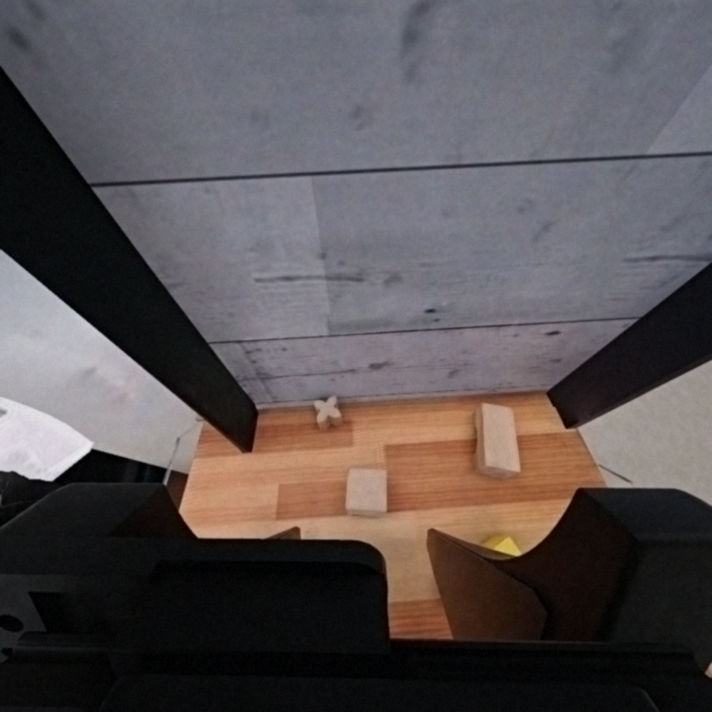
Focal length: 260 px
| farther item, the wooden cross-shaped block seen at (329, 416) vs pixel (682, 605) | The wooden cross-shaped block seen at (329, 416) |
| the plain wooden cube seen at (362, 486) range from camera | 0.20 meters |
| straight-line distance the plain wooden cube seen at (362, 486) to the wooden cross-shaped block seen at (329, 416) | 0.09 meters |
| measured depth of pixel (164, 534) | 0.05 meters |
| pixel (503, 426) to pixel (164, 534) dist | 0.27 meters |
